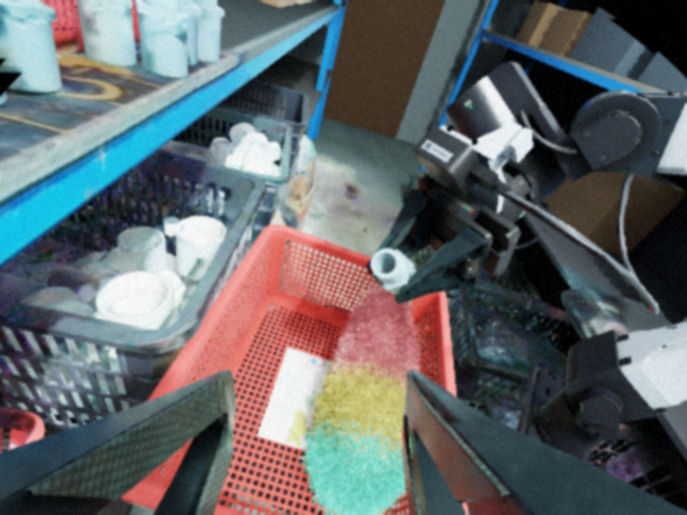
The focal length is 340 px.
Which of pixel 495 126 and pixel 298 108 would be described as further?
pixel 298 108

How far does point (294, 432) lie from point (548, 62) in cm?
169.1

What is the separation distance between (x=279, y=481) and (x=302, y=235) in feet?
0.978

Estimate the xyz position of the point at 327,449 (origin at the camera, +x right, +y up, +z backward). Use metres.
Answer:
(-0.016, -0.194, -0.346)

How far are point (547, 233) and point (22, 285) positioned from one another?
141.0 centimetres

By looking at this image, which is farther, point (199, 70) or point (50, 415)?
point (50, 415)

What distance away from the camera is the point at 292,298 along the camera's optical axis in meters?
0.546

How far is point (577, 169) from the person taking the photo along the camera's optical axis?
0.275m

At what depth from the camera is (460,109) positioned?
31.6cm

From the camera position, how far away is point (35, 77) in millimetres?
193

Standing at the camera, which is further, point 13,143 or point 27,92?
point 27,92

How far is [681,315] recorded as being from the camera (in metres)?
1.025

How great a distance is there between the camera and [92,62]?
0.851 ft

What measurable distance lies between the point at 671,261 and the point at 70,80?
1.637 m

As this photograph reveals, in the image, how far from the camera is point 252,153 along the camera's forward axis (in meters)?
0.779

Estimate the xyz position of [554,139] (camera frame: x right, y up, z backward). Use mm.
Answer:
(178, 99, -285)

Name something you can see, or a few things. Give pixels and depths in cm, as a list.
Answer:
- red mesh basket [294, 422]: 41.3 cm
- black crate [149, 358]: 31.9 cm
- multicolor feather duster [368, 469]: 32.2 cm
- pipe adapter [390, 278]: 26.5 cm

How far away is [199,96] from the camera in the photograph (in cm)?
32.2
